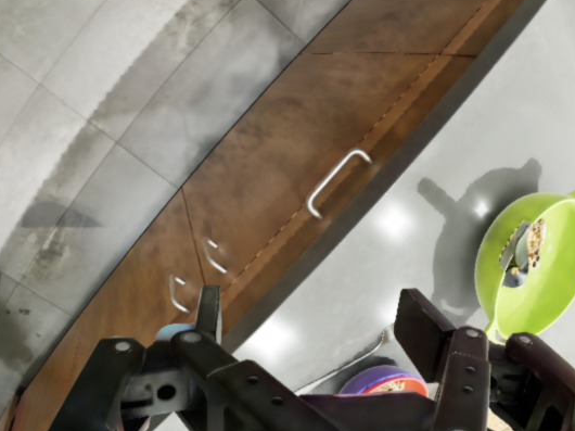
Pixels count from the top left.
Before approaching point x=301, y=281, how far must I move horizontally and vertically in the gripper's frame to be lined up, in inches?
right: 1.7 and down: 4.0

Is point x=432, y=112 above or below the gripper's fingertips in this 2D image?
above

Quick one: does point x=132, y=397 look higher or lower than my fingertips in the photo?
lower

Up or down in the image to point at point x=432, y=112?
up

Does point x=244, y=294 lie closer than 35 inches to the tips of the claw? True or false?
true

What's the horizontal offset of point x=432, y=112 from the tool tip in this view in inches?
right: 7.8

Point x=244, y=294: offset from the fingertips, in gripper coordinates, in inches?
left: 0.6, down: 6.5 and forward: 14.5

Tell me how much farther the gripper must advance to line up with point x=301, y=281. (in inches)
10.3

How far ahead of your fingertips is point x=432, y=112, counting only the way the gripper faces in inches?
11.9

